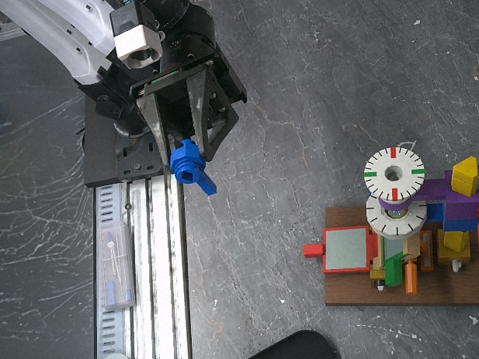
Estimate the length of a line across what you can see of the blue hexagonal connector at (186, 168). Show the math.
Real span ≈ 3.1 cm
Edges: (174, 175), (205, 160)
Span in the image = √((205 - 174)² + (175 - 160)²) = 34 px
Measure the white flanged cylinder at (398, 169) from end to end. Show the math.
Real span ≈ 5.7 cm
Edges: (374, 194), (415, 153)
Span in the image = √((415 - 374)² + (194 - 153)²) = 58 px
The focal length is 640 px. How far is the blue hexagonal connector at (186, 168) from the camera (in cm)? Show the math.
Depth = focal length × real span / span in the image = 640 × 3.1 / 34 = 58.4 cm
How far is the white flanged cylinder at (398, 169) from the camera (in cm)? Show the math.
Depth = focal length × real span / span in the image = 640 × 5.7 / 58 = 62.9 cm
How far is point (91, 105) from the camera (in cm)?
102.5
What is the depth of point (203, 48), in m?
0.650
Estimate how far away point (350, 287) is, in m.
0.810
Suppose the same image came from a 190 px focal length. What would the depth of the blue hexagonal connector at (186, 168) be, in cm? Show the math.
Depth = focal length × real span / span in the image = 190 × 3.1 / 34 = 17.3 cm
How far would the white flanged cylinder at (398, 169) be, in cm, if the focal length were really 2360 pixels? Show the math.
Depth = focal length × real span / span in the image = 2360 × 5.7 / 58 = 231.9 cm
